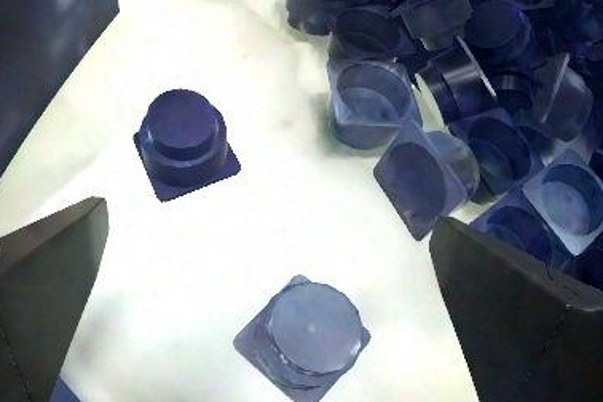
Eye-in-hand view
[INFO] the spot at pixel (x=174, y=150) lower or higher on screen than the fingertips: higher
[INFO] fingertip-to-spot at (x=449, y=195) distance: 9.6 cm
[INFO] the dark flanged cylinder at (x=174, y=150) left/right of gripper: left
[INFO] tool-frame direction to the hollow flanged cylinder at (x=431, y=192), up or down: down
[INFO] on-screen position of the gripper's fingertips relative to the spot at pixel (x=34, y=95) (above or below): below
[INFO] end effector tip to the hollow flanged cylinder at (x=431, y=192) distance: 12.3 cm
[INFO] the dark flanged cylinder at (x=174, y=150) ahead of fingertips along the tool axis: 7.6 cm
